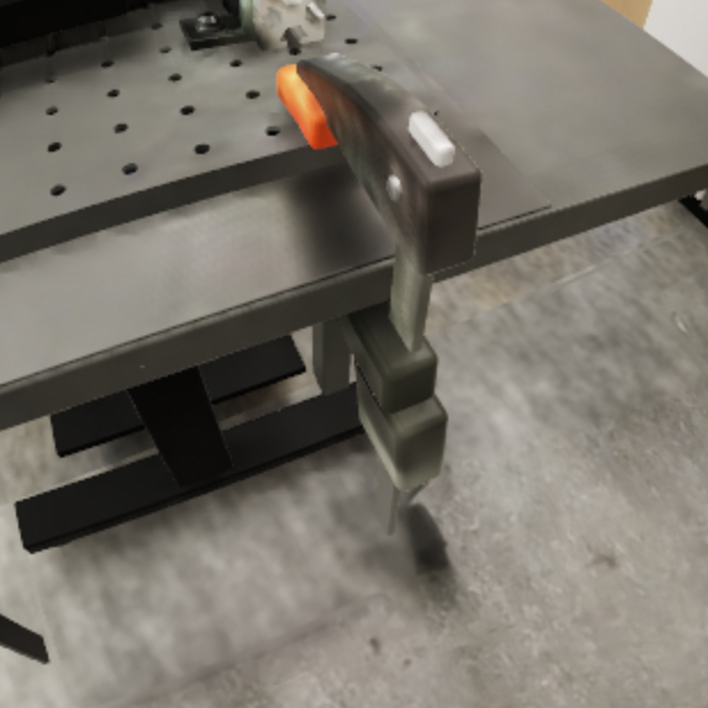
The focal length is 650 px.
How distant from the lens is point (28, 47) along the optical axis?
251 mm

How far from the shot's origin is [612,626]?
0.832m

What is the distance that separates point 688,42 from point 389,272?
1.247 metres

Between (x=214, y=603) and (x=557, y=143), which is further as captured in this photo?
(x=214, y=603)

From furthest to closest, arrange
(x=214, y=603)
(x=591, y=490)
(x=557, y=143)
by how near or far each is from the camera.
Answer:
(x=591, y=490), (x=214, y=603), (x=557, y=143)

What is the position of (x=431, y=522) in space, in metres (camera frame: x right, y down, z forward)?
(0.108, 0.252, 0.937)

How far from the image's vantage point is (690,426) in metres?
1.017

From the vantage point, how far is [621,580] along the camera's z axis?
0.871 metres

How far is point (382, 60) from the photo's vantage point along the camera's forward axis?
0.242m

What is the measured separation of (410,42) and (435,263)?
0.172 m

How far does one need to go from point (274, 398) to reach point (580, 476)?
505 millimetres

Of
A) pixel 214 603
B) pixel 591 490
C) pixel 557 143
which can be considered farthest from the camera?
pixel 591 490

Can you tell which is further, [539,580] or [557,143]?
[539,580]

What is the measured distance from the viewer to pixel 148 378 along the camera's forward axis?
188mm

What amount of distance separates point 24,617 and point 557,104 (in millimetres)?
962

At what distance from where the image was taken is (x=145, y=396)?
68.9cm

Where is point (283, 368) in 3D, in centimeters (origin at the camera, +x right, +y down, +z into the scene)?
(-10.5, 2.3, 97.4)

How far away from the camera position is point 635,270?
1.229 metres

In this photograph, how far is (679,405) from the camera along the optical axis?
1042 mm

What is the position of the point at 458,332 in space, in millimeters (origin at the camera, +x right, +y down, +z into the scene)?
(185, -38, 1138)

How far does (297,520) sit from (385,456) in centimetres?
73.7

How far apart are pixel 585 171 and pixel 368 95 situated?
0.104 meters
